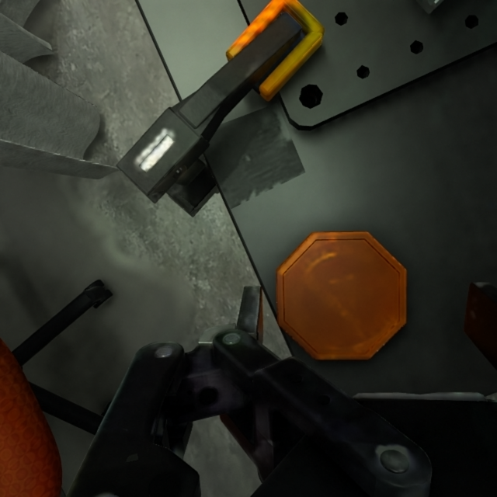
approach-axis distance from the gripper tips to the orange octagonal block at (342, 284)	0.03 m
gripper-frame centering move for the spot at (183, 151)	0.07 m to the left, 0.06 m up
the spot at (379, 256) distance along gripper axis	0.03 m
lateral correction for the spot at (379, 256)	right
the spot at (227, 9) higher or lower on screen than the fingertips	higher
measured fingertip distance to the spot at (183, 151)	0.09 m
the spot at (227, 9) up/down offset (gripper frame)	0.12 m up
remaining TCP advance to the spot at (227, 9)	0.07 m
